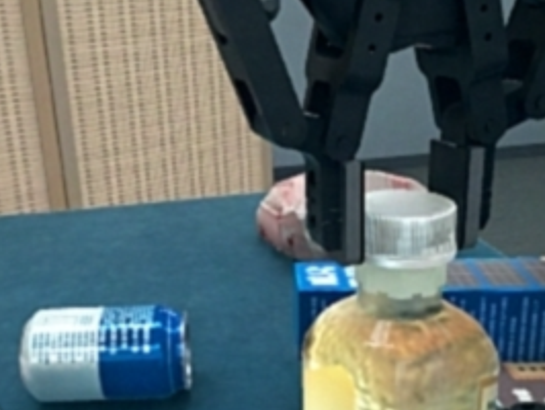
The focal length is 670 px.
Question: Estimate the depth separation of the surface at x=23, y=144 relative to the surface at x=111, y=380. Answer in cm. Return JSON.
Answer: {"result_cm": 74.0}

Question: Of the surface at x=257, y=160 and the surface at x=347, y=91, which is a longer way from the camera? Return JSON.
Answer: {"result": "surface at x=257, y=160"}

Question: distance from camera to the surface at x=294, y=224 (cm)? Return JSON.
Answer: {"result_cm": 67.3}

Question: Estimate the camera's range to the surface at x=459, y=21. Answer in cm. Return JSON.
Answer: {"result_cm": 22.4}

Question: Does the surface at x=449, y=27 sit beyond the 14 cm mark from the camera? Return JSON.
Answer: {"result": true}

